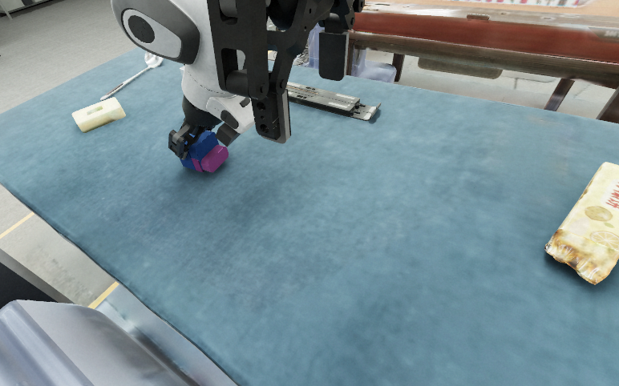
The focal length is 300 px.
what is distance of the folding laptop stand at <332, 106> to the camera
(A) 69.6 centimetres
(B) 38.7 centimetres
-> A
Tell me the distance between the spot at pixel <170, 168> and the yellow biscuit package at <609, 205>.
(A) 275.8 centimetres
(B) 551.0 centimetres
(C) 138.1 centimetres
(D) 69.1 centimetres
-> D
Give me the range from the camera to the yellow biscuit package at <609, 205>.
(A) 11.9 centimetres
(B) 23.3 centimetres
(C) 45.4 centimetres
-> C
